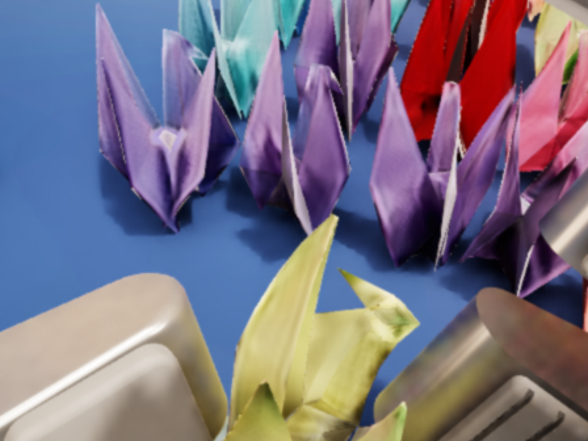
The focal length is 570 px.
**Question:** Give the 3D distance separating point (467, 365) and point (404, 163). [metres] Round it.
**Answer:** 0.11

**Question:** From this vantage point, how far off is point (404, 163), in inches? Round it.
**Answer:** 6

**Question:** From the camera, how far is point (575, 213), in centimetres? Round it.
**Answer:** 7

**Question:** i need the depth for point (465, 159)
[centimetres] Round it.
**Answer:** 17

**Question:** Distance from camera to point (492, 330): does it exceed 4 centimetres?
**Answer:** yes

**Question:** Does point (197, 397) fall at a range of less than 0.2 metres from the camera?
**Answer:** yes

